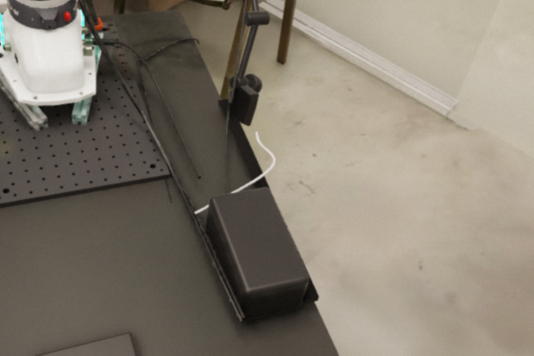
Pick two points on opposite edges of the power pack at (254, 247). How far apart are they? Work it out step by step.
Actual size ≈ 21.4 cm
Opposite edges: (232, 193), (281, 311)
Size in pixels = √((281 − 232)² + (311 − 193)²) = 128 px
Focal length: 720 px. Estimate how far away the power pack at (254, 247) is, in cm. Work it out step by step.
Distance from the camera = focal length × actual size ÷ size in pixels = 720 × 21.4 ÷ 128 = 120.4 cm
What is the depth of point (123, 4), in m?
2.565
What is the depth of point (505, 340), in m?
2.125
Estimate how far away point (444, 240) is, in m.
2.353
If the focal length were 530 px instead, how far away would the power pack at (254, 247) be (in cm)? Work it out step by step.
Distance from the camera = focal length × actual size ÷ size in pixels = 530 × 21.4 ÷ 128 = 88.6 cm
